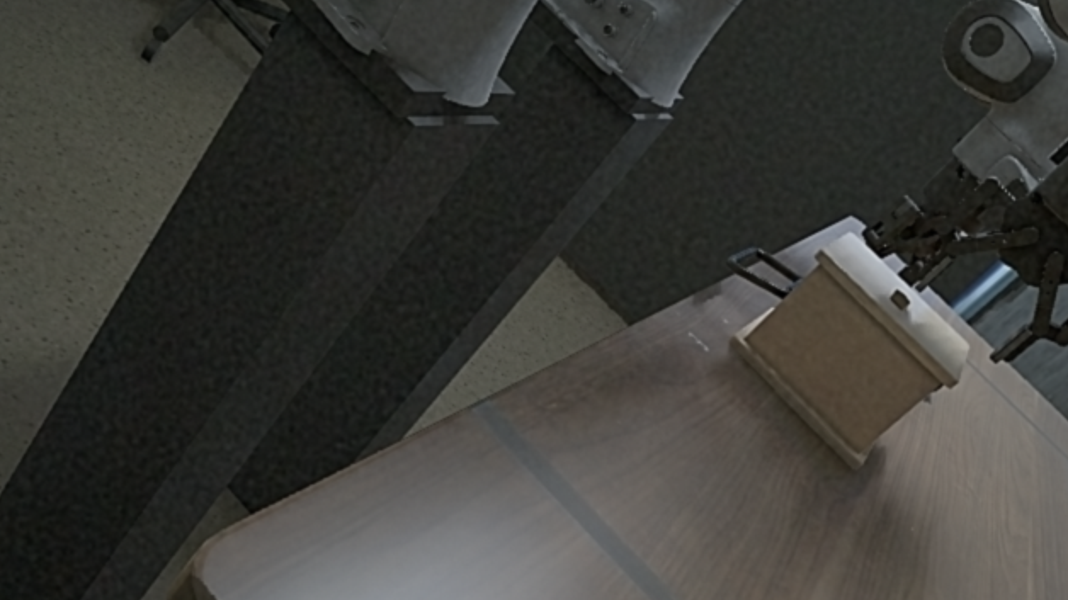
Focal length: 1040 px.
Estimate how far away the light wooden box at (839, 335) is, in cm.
83.0
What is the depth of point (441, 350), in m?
1.41
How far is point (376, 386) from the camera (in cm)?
147.0
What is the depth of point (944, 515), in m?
0.92
